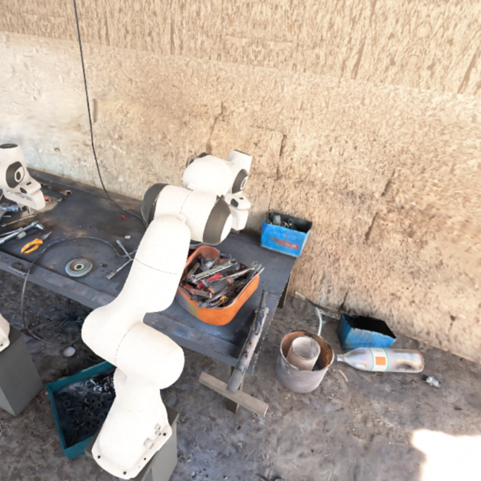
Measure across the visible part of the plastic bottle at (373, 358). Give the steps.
Real size: about 34.7 cm
Edge pixels: (335, 357), (423, 361)
Size in the image = sqrt((423 - 335)^2 + (361 - 357)^2) = 88 px
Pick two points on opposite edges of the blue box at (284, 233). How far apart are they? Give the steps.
Real size: about 18.5 cm
Edge pixels: (262, 226), (306, 240)
Size in the image = sqrt((306 - 262)^2 + (240 - 226)^2) = 46 px
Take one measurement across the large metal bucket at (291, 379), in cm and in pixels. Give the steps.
Real size: about 24.4 cm
Edge pixels: (285, 386), (317, 334)
Size in the image = sqrt((317 - 285)^2 + (386 - 334)^2) = 61 px
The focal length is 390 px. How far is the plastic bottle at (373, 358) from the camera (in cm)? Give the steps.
Depth = focal length * real size / size in the image = 390 * 34.7 / 88 = 153.8 cm
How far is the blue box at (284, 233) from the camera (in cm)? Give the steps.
Depth = focal length * real size / size in the image = 390 * 18.5 / 46 = 156.8 cm
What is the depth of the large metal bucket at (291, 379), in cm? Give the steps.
Depth = focal length * real size / size in the image = 390 * 24.4 / 61 = 156.0 cm
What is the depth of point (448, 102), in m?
1.210
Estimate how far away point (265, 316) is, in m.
1.360
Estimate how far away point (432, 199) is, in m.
1.382
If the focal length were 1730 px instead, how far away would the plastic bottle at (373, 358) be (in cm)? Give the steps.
Depth = focal length * real size / size in the image = 1730 * 34.7 / 88 = 682.2 cm
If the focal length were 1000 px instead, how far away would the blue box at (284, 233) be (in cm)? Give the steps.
Depth = focal length * real size / size in the image = 1000 * 18.5 / 46 = 402.2 cm
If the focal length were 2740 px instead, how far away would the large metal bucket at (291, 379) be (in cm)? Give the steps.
Depth = focal length * real size / size in the image = 2740 * 24.4 / 61 = 1096.0 cm
